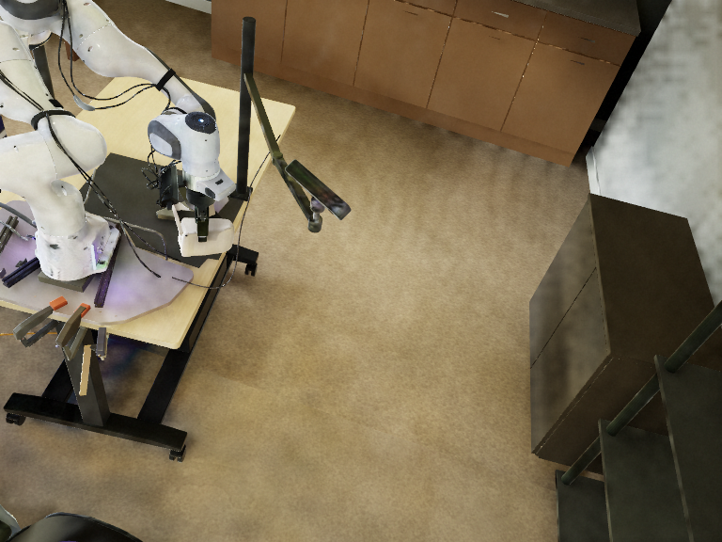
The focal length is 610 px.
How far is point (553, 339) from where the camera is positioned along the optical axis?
2.382 metres

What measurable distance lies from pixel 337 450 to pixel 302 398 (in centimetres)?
24.8

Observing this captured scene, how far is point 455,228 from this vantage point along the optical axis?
3.207 m

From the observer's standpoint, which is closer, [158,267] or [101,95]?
[158,267]

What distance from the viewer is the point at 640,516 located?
1.795 metres

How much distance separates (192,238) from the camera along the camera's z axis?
1606mm

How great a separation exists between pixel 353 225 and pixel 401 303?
53.8cm

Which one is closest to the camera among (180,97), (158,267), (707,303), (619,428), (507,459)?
(180,97)

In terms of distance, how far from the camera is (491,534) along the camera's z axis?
82.47 inches

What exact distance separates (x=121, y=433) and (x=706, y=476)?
171.0 cm

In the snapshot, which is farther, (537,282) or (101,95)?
(537,282)

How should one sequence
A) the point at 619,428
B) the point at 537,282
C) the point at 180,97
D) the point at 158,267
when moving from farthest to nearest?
the point at 537,282, the point at 619,428, the point at 158,267, the point at 180,97

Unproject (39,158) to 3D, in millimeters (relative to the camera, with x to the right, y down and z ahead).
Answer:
(-677, -236, 1281)

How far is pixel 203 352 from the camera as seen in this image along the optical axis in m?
2.400

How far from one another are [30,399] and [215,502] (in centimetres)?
70.4

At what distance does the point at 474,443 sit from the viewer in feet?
7.647

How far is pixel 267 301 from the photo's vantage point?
2.636 meters

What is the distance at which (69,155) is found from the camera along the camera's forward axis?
50.69 inches

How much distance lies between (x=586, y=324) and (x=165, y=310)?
4.514 feet

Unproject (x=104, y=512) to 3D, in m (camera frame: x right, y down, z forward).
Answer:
(-0.809, 0.761, 1.924)

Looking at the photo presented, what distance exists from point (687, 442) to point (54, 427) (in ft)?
6.434

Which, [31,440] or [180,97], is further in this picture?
[31,440]

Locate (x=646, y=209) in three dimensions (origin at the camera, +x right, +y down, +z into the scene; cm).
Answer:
(112.1, -24.2, 239.4)
